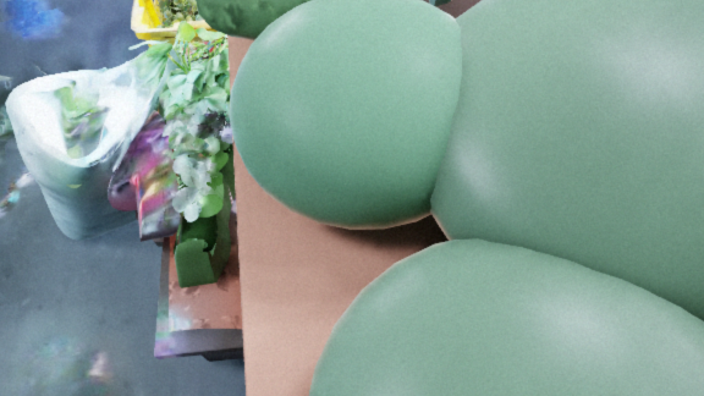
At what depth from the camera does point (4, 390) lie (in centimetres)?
114.2

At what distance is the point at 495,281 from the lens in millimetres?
427

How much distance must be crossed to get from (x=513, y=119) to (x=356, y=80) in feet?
0.421

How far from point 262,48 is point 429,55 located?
6.08 inches

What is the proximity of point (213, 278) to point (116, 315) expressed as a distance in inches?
16.17

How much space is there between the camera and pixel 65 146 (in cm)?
102.0

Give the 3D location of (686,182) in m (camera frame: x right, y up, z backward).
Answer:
(0.231, 0.012, -0.442)

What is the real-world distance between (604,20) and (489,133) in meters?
0.141

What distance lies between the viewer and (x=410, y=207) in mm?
495

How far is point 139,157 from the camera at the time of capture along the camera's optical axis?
0.983 metres

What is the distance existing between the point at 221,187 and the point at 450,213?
19.57 inches

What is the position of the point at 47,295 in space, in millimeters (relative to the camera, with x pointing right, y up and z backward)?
(-685, -220, -1228)

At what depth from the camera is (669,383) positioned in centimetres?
39.1

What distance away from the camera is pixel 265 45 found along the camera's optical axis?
53.0cm

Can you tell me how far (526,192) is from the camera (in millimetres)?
455

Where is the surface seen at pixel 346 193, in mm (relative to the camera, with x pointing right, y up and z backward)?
(-6, 4, -483)

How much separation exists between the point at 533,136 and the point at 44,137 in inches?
33.58

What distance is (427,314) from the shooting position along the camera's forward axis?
416mm
